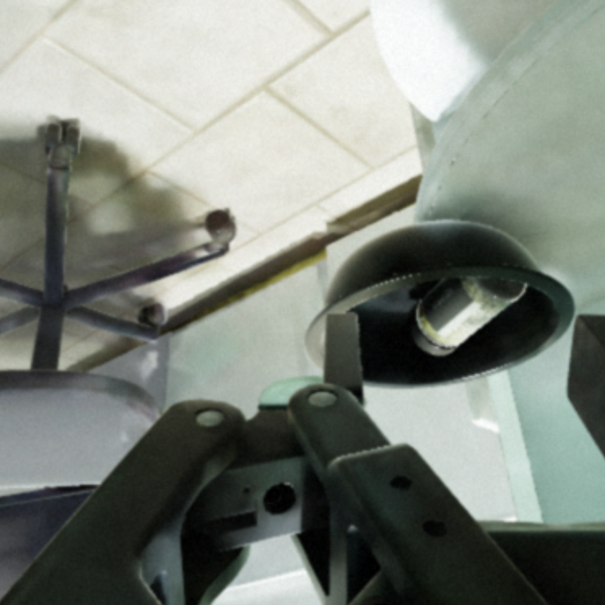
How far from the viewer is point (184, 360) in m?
1.676

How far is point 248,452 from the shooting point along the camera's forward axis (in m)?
0.118

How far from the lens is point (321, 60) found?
3.659 ft

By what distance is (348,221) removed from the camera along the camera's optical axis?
1.515 m

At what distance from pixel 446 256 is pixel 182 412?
12.70 inches

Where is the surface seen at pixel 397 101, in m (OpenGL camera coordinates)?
(0.165, 0.348, -1.205)

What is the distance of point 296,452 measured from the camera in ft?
0.387

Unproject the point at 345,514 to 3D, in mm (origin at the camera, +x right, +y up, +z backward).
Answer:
(6, -28, -99)

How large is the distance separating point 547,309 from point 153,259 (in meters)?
1.222

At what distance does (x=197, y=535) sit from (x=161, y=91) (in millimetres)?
1126

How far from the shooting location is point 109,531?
3.66 inches

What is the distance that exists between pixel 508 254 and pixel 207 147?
935mm

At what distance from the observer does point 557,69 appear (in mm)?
345

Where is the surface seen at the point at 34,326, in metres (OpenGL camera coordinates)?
(-0.661, -0.051, -1.831)

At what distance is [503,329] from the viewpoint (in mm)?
533

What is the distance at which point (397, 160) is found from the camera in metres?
1.343
